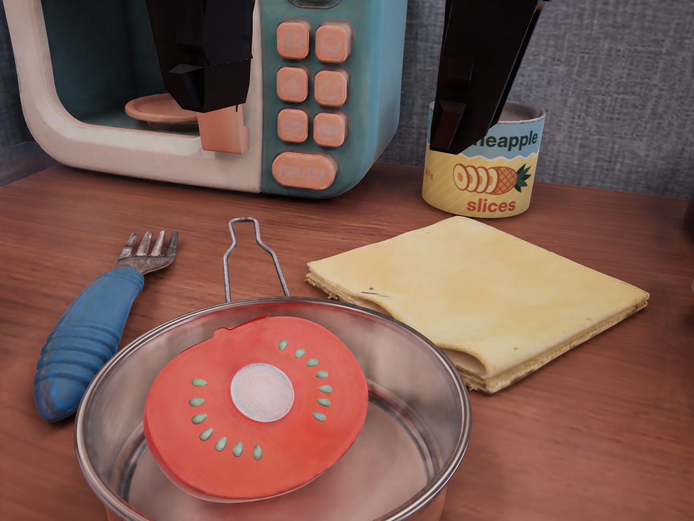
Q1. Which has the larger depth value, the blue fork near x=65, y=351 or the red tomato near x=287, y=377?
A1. The blue fork.

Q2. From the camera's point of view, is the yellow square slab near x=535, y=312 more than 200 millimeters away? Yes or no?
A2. Yes.

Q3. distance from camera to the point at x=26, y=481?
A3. 164 millimeters.

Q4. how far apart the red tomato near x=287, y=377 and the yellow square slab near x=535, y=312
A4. 119 millimeters.

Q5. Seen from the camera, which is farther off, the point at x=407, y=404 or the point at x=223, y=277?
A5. The point at x=223, y=277.

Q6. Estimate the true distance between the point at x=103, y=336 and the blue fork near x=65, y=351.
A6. 13 millimeters.

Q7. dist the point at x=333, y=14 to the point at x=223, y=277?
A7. 147 millimeters.

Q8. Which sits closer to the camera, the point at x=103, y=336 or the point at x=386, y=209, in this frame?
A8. The point at x=103, y=336.

